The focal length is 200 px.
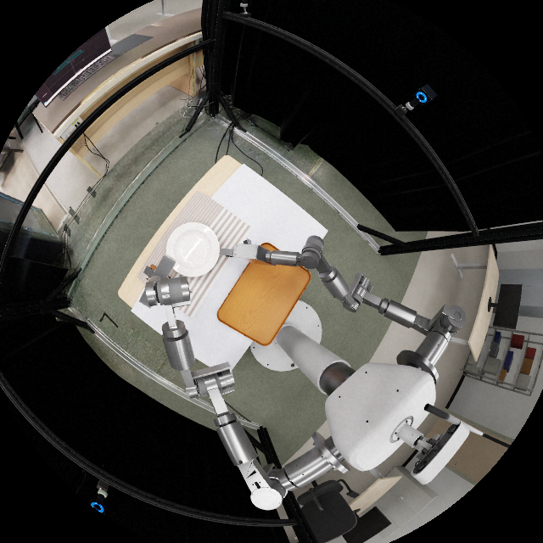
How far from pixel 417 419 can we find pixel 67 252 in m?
2.353

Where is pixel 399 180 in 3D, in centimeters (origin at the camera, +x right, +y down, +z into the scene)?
(97.9, -69.9, 124.1)

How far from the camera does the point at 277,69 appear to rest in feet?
2.948

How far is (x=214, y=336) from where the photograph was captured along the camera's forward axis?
0.783 m

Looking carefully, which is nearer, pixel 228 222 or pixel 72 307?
pixel 228 222

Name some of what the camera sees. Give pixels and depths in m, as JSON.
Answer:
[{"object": "orange-brown tray", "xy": [268, 308], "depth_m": 0.838}, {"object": "white plate", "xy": [198, 250], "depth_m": 0.764}]

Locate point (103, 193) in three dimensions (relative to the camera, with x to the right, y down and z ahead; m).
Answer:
(-1.397, -0.647, 1.207)

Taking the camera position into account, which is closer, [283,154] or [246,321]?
[246,321]

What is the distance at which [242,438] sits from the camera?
16.12 inches

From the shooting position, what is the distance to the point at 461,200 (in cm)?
73.0

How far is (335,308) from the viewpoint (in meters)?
1.687

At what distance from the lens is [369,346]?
179.0cm

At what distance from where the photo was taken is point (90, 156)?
3.747ft

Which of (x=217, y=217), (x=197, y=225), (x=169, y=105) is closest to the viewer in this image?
(x=197, y=225)

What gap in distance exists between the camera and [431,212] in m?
1.227

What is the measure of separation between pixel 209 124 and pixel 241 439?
6.842 ft

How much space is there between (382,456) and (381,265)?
5.850 feet

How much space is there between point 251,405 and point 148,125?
2.668 metres
